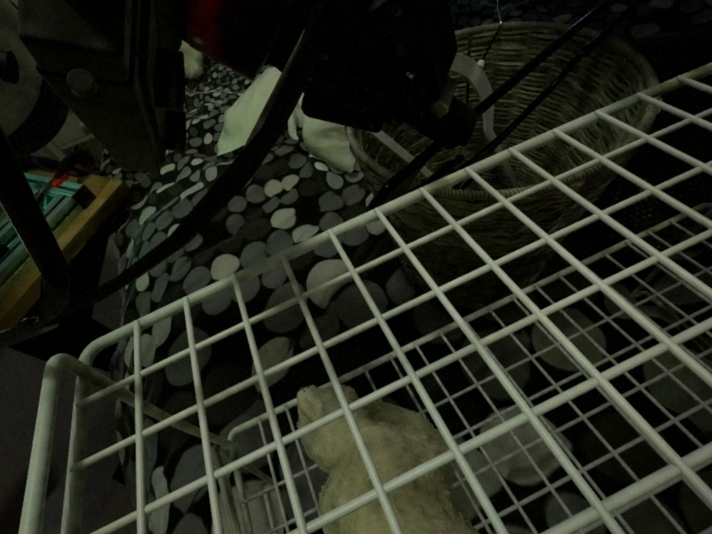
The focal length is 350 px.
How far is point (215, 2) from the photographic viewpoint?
138 mm

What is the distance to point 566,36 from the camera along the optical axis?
0.26 metres

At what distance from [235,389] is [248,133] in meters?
0.71

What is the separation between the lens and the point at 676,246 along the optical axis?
5.91 inches

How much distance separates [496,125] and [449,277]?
0.750 ft

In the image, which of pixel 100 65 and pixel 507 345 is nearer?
pixel 100 65

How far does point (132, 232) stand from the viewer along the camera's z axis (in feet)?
2.33

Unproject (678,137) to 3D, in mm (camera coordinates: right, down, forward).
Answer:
(425, -175, 514)

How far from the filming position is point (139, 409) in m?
0.14

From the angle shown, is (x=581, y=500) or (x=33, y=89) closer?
(x=33, y=89)

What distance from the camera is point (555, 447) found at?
11.3 centimetres

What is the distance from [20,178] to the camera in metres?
0.06

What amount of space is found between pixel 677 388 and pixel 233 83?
1065mm

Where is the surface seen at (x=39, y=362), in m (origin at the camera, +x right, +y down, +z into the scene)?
(-1.358, 0.409, 1.345)

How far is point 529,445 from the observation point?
28.3 centimetres

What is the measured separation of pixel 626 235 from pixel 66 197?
2.880 feet

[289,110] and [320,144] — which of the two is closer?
[289,110]
